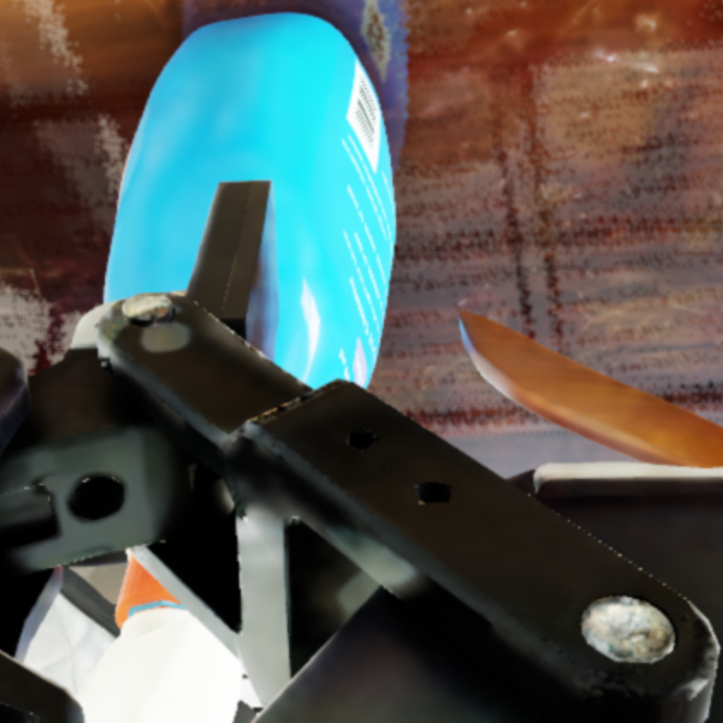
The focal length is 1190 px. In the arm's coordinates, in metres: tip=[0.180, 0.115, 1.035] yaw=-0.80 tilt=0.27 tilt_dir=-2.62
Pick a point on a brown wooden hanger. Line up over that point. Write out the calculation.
Brown wooden hanger: pixel (663, 426)
Where the gripper would land: above the image
Error right in the image ≈ 0.056 m
Error up in the image ≈ -0.182 m
Image right, in the arm's axes = (cos(yaw), sin(yaw)) = (cos(-0.80), sin(-0.80)) = (0.697, -0.717)
Image up, in the arm's axes = (-sin(yaw), cos(yaw)) = (0.717, 0.697)
Move = error right × image right + error up × image up = 0.056 × (0.697, -0.717) + (-0.182) × (0.717, 0.697) = (-0.091, -0.167) m
Target = tip + move = (0.180, 0.115) + (-0.091, -0.167) = (0.089, -0.052) m
Length of the move = √((-0.091)² + (-0.167)²) = 0.190 m
Already lined up (within 0.02 m)? 0.190 ≥ 0.02, so no
